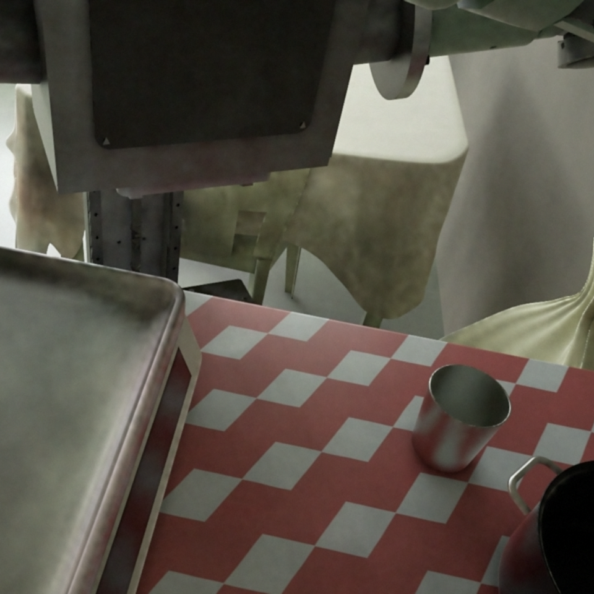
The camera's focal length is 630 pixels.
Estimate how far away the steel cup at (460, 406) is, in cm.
55.3
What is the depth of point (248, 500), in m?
0.517
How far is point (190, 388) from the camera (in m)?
0.547
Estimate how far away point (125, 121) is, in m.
0.524
